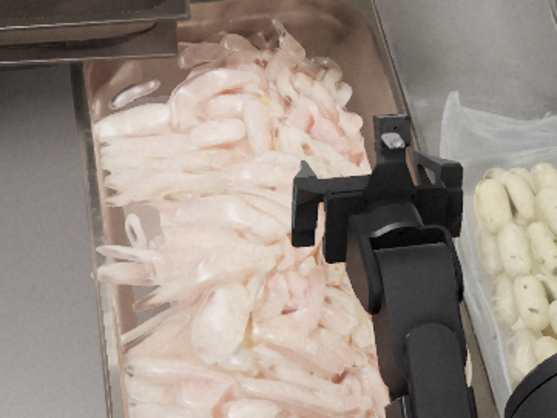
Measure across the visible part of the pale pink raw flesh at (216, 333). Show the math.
Actual span ≈ 7.1 cm
Endpoints: (203, 360), (240, 285)
Span in pixels = √((240 − 203)² + (360 − 285)²) = 84 px
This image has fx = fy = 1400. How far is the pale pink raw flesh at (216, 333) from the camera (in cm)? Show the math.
Depth = focal length × actual span ÷ span in pixels = 1400 × 7.1 ÷ 84 = 118.3 cm
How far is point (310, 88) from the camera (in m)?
1.447
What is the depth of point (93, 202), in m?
1.282
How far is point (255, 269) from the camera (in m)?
1.218
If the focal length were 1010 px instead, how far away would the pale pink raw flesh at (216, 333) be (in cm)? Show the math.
Depth = focal length × actual span ÷ span in pixels = 1010 × 7.1 ÷ 84 = 85.4 cm
